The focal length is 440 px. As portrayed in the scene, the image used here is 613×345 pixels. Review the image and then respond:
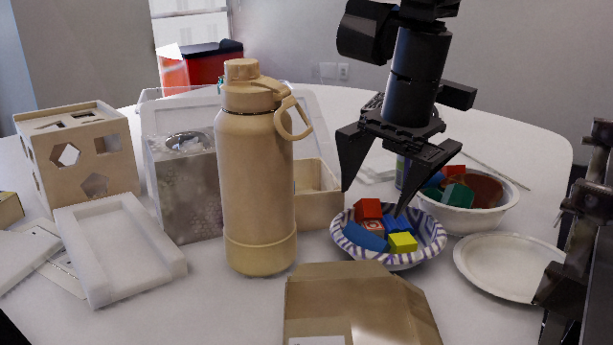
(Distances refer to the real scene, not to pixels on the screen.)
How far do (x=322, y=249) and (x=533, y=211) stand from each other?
0.354 metres

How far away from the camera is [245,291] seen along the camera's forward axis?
528 mm

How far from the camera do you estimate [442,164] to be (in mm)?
523

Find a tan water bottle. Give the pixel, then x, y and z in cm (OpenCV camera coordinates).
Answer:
(246, 161), at (-6.6, -1.2, 48.5)

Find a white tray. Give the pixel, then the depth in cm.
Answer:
(106, 270), 54.6 cm

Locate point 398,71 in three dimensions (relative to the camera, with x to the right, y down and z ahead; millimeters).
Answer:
(100, -110, 478)

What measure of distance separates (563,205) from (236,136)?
0.318 meters

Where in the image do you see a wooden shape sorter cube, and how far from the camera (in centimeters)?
[62, 184], 66.8 centimeters

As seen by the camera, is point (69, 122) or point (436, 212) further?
point (69, 122)

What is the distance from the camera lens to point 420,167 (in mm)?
472

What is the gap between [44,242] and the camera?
600mm

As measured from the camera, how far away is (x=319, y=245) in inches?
24.24

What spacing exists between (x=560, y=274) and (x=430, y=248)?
0.167 m

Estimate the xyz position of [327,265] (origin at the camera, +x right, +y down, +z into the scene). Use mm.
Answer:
(23, 106, 501)

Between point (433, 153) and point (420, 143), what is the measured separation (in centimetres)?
2.1

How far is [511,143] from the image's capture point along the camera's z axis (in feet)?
3.200

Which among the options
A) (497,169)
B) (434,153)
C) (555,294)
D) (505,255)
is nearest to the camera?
(555,294)

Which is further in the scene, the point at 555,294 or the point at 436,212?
the point at 436,212

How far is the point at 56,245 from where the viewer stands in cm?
60.1

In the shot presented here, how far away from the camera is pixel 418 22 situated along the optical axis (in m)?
0.470
